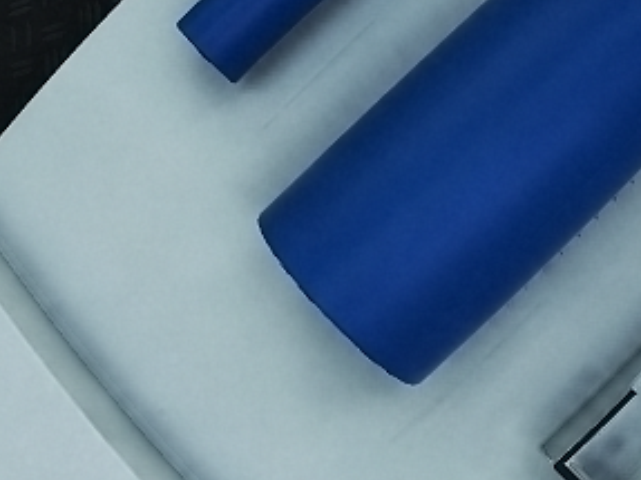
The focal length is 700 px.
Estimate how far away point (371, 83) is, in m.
0.116
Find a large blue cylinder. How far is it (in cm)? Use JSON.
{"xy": [539, 110], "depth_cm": 8.0}
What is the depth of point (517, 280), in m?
0.087
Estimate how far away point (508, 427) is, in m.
0.108
